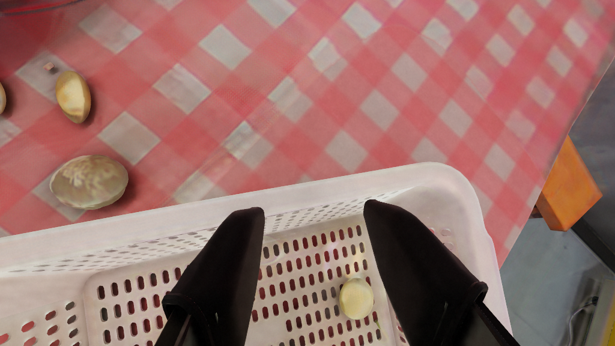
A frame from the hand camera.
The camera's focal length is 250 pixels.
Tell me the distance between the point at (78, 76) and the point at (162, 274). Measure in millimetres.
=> 163
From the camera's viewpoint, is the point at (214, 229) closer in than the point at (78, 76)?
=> Yes.
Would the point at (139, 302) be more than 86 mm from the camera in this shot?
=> Yes.
